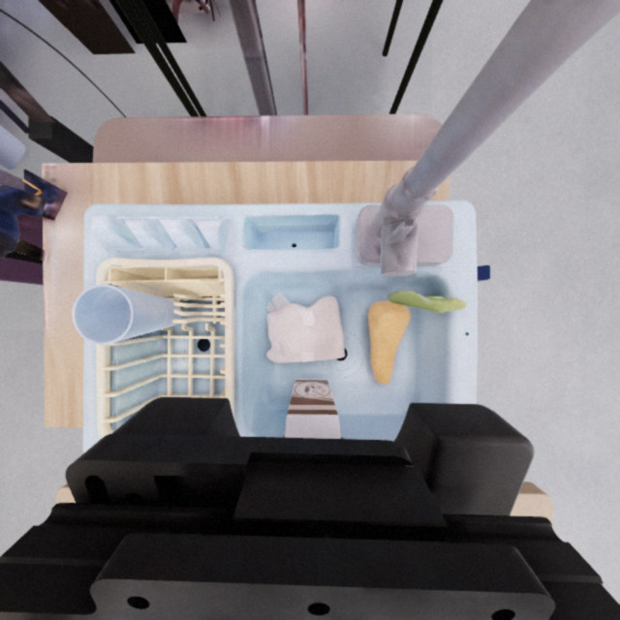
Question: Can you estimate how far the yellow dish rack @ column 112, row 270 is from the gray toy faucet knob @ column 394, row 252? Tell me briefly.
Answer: They're about 25.8 centimeters apart.

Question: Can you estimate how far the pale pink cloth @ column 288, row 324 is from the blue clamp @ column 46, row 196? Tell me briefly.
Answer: They're about 39.1 centimeters apart.

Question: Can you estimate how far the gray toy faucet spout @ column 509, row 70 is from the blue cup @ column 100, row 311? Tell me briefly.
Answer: They're about 27.8 centimeters apart.

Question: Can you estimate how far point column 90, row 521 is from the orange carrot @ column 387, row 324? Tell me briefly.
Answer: They're about 20.7 centimeters apart.

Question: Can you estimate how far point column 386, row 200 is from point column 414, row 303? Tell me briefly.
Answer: They're about 9.8 centimeters apart.

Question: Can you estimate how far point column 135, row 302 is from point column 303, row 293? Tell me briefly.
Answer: They're about 16.0 centimeters apart.

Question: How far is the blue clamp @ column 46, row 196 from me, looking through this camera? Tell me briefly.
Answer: 26.5 centimeters or so.

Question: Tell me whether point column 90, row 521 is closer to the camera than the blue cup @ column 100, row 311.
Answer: Yep

